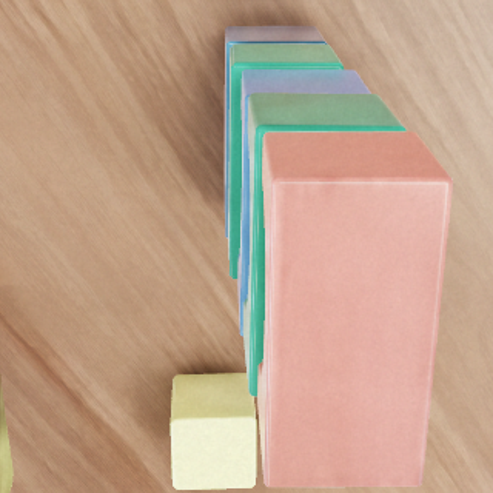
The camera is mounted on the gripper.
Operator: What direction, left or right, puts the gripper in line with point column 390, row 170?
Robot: Right.
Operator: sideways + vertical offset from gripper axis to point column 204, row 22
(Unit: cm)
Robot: Left 1.3cm; up 3.7cm.
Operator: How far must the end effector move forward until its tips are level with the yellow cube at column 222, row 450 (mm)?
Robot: 119mm.
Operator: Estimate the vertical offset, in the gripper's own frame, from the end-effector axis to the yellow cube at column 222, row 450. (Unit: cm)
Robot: Down 9.9cm.
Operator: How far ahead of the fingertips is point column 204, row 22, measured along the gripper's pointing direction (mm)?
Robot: 150mm.
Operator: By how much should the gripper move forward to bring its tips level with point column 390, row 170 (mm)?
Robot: 7mm.
